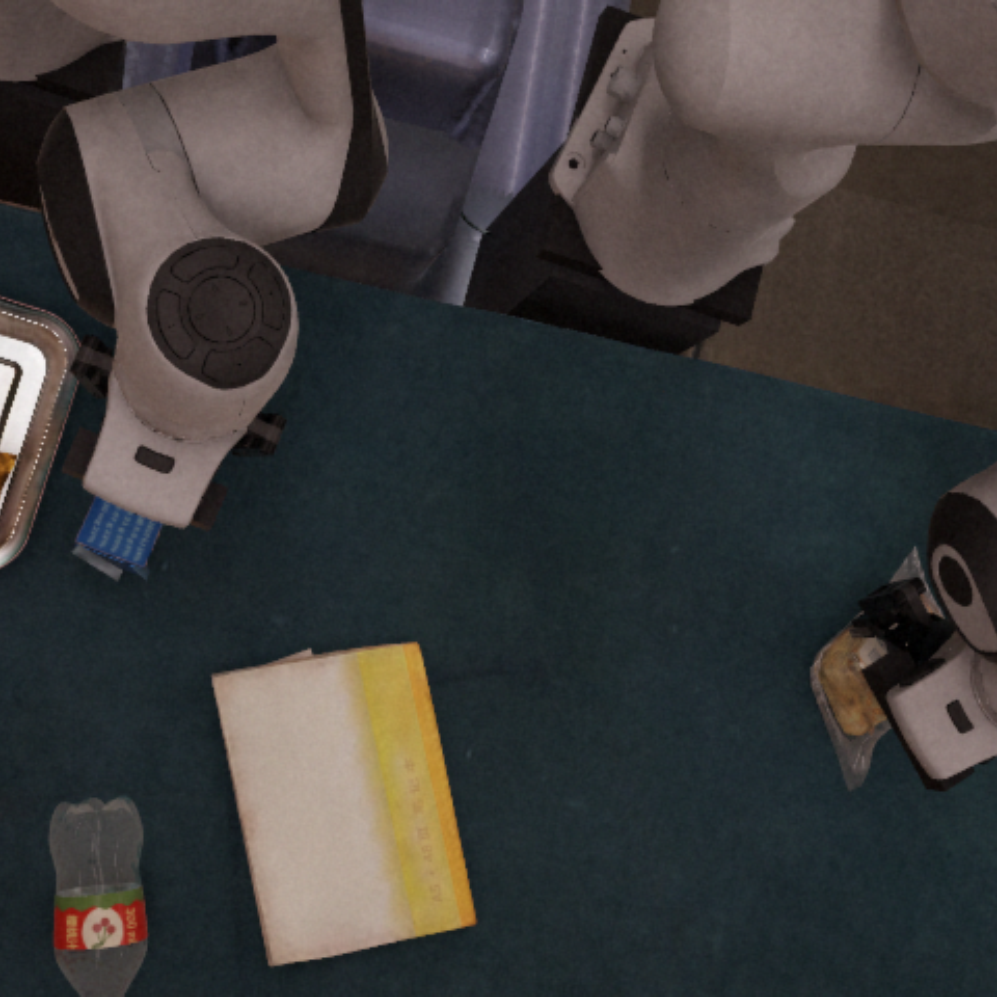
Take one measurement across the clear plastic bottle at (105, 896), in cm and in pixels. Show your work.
Actual size ~ 5.6 cm
Edges: (54, 899), (143, 895)
Apparent size = sqrt((143 - 54)**2 + (899 - 895)**2) = 89 px
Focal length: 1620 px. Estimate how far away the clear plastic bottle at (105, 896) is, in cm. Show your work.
Depth = focal length * actual size / apparent size = 1620 * 5.6 / 89 = 101.9 cm
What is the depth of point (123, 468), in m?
0.892
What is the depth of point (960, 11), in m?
0.740
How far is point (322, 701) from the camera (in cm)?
112.6
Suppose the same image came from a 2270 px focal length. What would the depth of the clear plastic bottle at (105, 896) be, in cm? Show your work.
Depth = focal length * actual size / apparent size = 2270 * 5.6 / 89 = 142.8 cm
